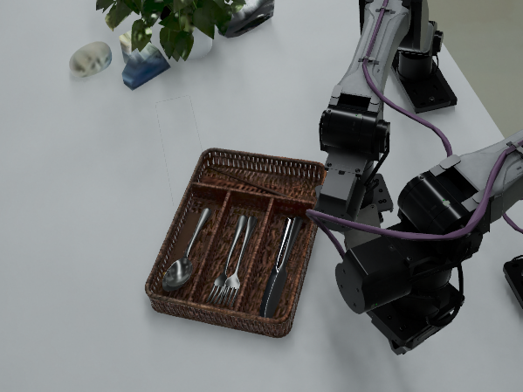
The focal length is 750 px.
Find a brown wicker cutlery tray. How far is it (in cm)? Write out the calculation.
Position in the image: (251, 278)
Edge pixels: (172, 222), (310, 253)
Apparent span = √((310 − 172)² + (253 − 222)²) = 141 px
Physical span ≈ 24.4 cm
Distance from the camera = focal length × physical span ÷ apparent span = 750 × 24.4 ÷ 141 = 129.8 cm
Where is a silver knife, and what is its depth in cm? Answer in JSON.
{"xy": [273, 273], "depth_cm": 124.2}
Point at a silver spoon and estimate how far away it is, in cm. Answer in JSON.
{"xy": [182, 275], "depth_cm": 126.0}
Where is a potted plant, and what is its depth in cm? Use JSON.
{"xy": [184, 25], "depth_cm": 155.3}
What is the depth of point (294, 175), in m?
1.387
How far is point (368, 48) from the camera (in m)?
1.015
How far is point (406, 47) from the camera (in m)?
1.137
